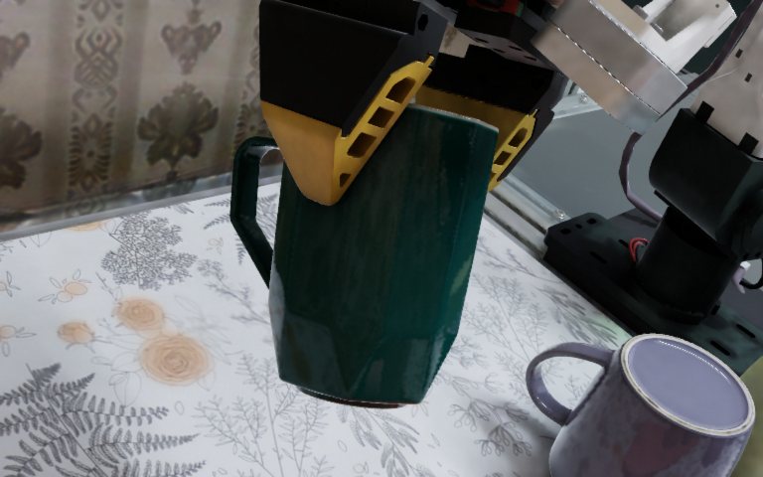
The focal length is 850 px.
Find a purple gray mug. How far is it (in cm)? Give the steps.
Pixel: (637, 419)
Opposite edges: (535, 405), (754, 405)
Size in pixels = 754 - 535 = 219 px
Real size: about 12.0 cm
Distance from the camera = focal length * real size / size in pixels = 850 * 12.0 / 219 = 46.6 cm
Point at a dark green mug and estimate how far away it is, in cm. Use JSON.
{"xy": [383, 311], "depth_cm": 30.4}
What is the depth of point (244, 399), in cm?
47.2
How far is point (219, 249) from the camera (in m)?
0.575
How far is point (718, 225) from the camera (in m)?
0.543
